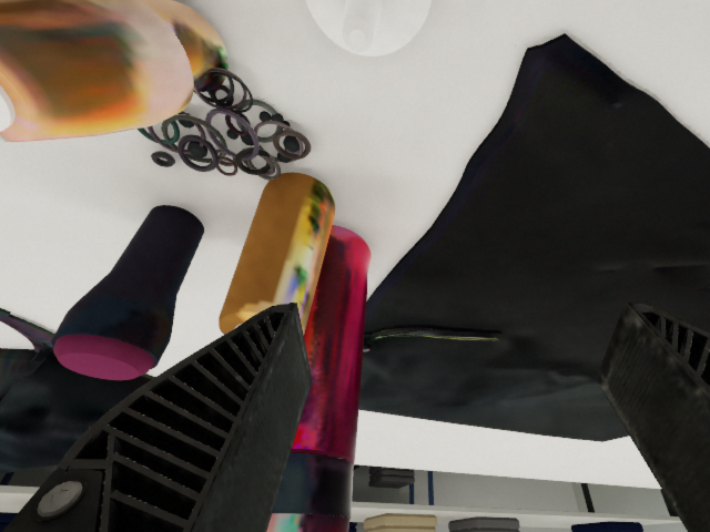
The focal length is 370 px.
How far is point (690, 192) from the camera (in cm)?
25.8
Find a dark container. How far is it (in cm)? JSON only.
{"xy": [87, 336], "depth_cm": 19.6}
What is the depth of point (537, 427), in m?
0.70
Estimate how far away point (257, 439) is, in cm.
6.4
